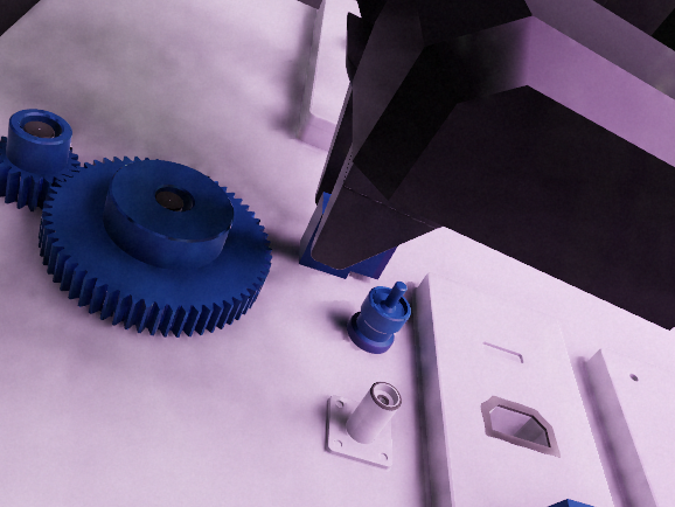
Quick check: width of the large blue gear at pixel (104, 261)?
A. 37 millimetres
B. 23 millimetres
C. 15 millimetres
D. 60 millimetres
Answer:
D
If I'm looking through this camera, how far away is the large blue gear at pixel (104, 261)?
A. 167 millimetres
B. 109 millimetres
Answer:
A
I'd like to know the width of the small blue stepped cylinder at pixel (392, 311).
A. 13 millimetres
B. 26 millimetres
Answer:
A
How long is the small blue stepped cylinder at pixel (392, 311) in reality?
A. 79 millimetres
B. 23 millimetres
C. 13 millimetres
D. 43 millimetres
Answer:
B
